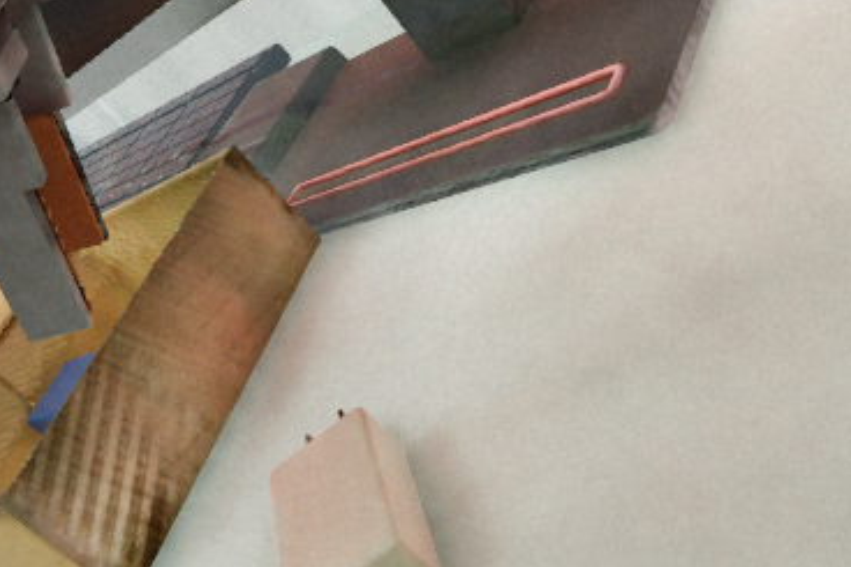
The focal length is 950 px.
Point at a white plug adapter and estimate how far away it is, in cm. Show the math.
Pixel: (331, 549)
Opposite edges: (277, 553), (420, 508)
Span in the image = sqrt((420 - 277)**2 + (553 - 508)**2) = 150 px
Real span ~ 3.7 cm
Distance from the camera = focal length * real span / span in the image = 950 * 3.7 / 150 = 23.4 cm
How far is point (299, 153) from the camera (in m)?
0.481
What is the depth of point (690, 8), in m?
0.316
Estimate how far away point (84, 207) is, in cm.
25.3
